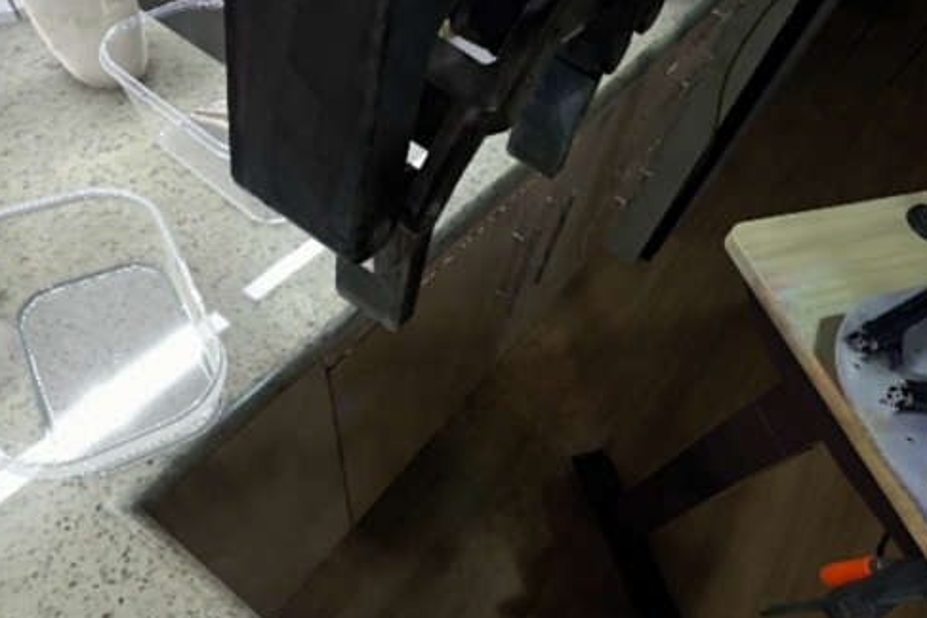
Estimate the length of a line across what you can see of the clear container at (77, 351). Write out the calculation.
Physical span ≈ 19.1 cm
Edge pixels: (51, 195), (120, 470)
Apparent span = √((120 − 51)² + (470 − 195)²) = 284 px
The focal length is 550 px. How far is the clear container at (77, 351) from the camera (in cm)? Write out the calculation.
Depth = focal length × physical span / apparent span = 550 × 19.1 / 284 = 37.0 cm
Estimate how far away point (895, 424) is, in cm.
51.1
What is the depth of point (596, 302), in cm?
158.7
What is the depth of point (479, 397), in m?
1.382
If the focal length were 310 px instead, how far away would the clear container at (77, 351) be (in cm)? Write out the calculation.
Depth = focal length × physical span / apparent span = 310 × 19.1 / 284 = 20.8 cm
